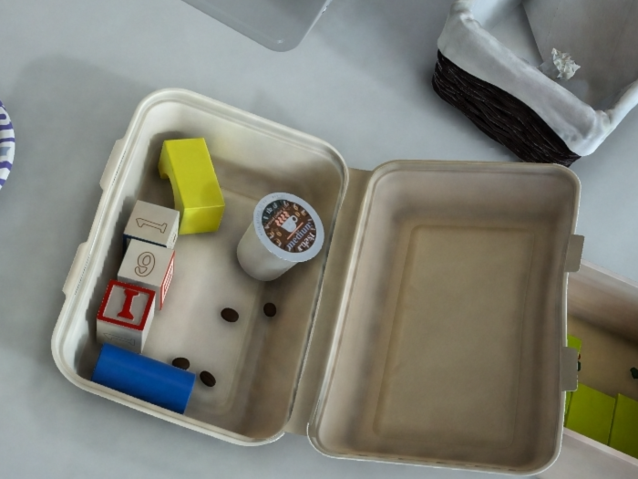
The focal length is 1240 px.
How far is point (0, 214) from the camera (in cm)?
83.0
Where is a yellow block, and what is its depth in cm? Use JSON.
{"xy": [203, 216], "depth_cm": 82.8}
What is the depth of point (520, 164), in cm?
81.9
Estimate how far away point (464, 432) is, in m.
0.736
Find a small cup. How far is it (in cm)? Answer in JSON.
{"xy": [277, 222], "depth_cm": 80.4}
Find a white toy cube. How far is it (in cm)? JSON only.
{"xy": [146, 229], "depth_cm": 80.4}
